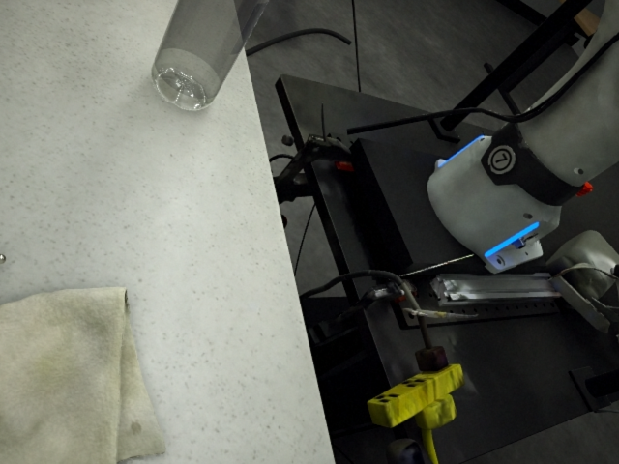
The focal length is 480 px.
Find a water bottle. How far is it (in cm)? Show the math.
Position in the image: (200, 37)
Opposite edges: (168, 23), (235, 60)
Size in the image = √((235 − 168)² + (60 − 23)²) = 77 px
True size ≈ 6.9 cm
Distance from the camera = focal length × true size ÷ size in the image = 480 × 6.9 ÷ 77 = 43.0 cm
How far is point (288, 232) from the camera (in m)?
1.742
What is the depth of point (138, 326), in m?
0.347
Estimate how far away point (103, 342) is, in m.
0.313
